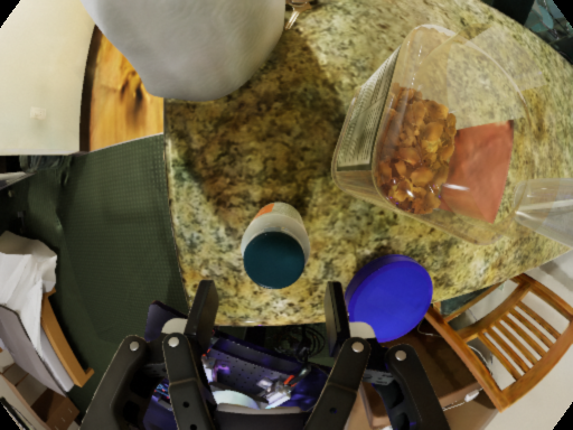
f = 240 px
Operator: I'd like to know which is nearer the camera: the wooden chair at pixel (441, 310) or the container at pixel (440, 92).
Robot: The container
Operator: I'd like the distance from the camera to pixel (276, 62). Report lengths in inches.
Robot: 8.5 in
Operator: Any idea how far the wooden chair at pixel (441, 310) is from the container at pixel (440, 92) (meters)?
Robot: 0.914 m
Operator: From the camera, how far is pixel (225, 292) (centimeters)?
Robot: 26.0 cm
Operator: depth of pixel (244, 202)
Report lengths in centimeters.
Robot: 24.1 cm
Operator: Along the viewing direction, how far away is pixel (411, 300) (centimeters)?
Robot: 24.0 cm
